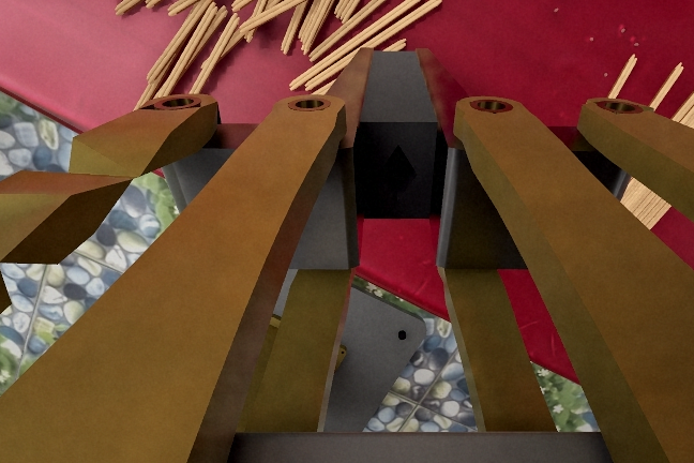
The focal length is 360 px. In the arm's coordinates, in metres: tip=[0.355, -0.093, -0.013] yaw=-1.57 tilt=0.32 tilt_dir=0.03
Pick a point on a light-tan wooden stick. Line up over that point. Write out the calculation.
Light-tan wooden stick: at (166, 92)
Spot straight below the gripper: (393, 89)
Error right in the image ≈ -0.085 m
Error up in the image ≈ -0.002 m
Image right, in the arm's axes = (cos(yaw), sin(yaw)) = (cos(-1.57), sin(-1.57)) = (0.001, -1.000)
Image up, in the arm's axes = (-sin(yaw), cos(yaw)) = (1.000, 0.001)
Move = error right × image right + error up × image up = -0.085 × (0.001, -1.000) + (-0.002) × (1.000, 0.001) = (-0.002, 0.085) m
Target = tip + move = (0.355, -0.093) + (-0.002, 0.085) = (0.353, -0.008) m
Length of the move = √((-0.002)² + 0.085²) = 0.085 m
Already lined up (within 0.02 m)? 0.085 ≥ 0.02, so no
